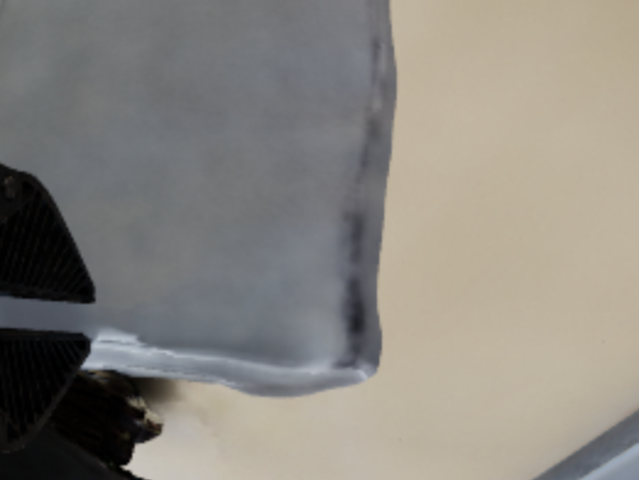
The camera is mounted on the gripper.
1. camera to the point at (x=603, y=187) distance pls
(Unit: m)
about 0.456 m
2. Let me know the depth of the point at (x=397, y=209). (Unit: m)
about 0.493 m
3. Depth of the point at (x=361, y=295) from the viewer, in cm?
about 20.6 cm
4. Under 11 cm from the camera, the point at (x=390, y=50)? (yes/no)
no
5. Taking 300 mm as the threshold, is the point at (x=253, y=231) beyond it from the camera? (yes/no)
no
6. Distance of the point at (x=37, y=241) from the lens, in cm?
about 16.3 cm
